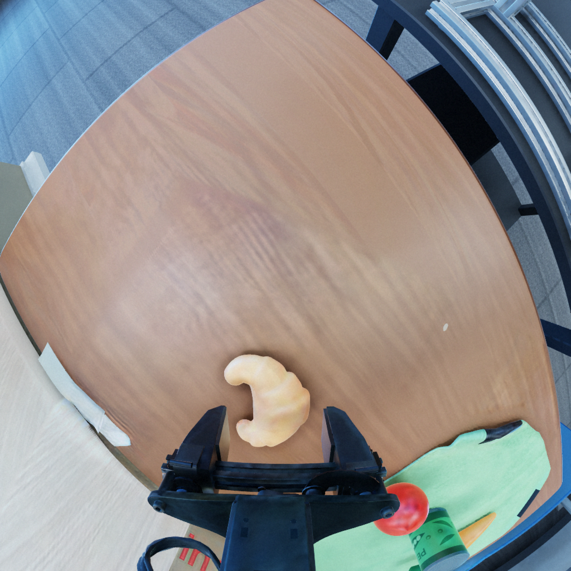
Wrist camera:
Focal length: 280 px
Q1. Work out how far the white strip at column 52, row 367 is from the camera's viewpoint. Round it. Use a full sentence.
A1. The distance between the lens and the white strip at column 52, row 367 is 17 centimeters.

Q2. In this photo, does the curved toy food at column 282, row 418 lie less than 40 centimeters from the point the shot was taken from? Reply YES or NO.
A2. YES.

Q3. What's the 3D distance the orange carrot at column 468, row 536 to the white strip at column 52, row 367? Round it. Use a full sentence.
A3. The orange carrot at column 468, row 536 and the white strip at column 52, row 367 are 44 centimeters apart.

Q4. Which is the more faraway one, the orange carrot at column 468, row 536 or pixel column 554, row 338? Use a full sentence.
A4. When the orange carrot at column 468, row 536 and pixel column 554, row 338 are compared by camera distance, the farther is pixel column 554, row 338.

